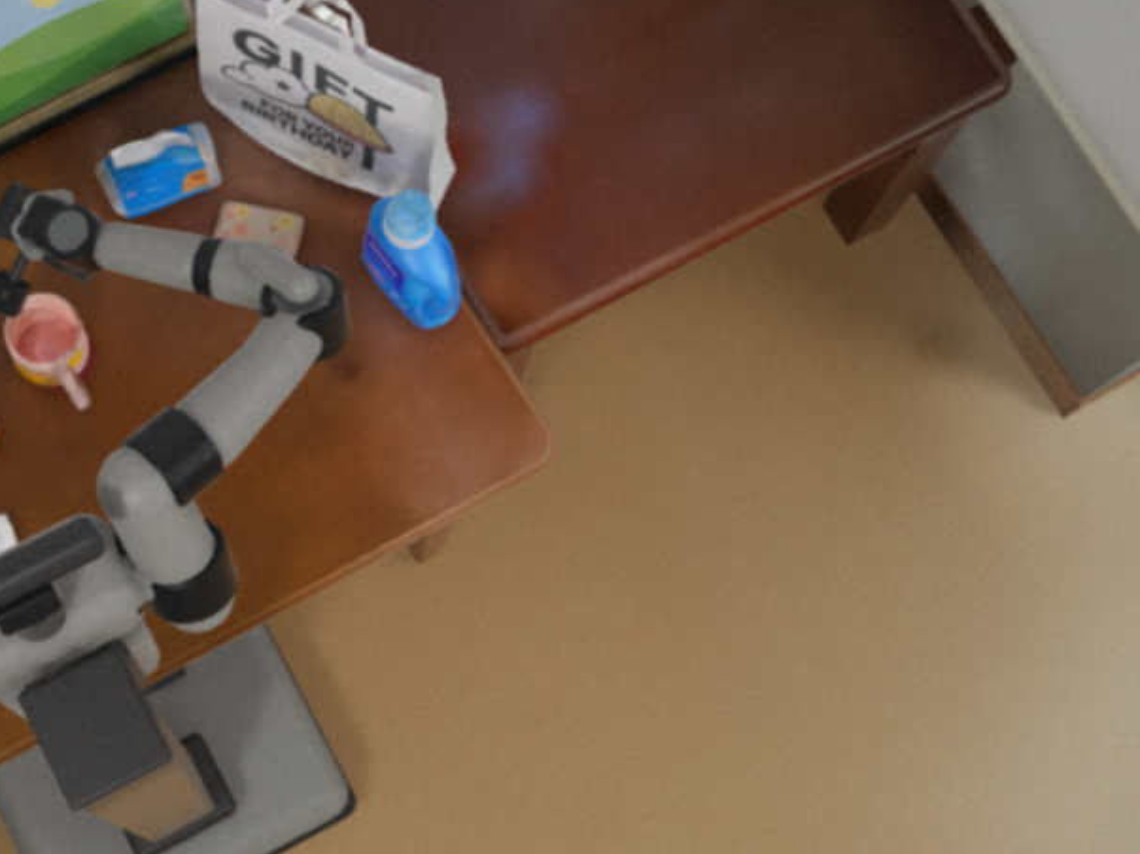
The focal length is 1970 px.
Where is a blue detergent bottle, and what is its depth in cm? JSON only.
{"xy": [430, 271], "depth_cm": 238.5}
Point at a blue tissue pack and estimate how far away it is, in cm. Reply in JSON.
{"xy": [165, 182], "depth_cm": 252.3}
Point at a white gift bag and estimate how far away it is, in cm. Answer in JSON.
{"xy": [343, 99], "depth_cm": 236.7}
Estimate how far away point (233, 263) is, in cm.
206.2
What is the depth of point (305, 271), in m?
2.010
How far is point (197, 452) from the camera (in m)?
1.904
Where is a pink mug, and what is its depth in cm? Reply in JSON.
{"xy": [53, 348], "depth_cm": 249.3}
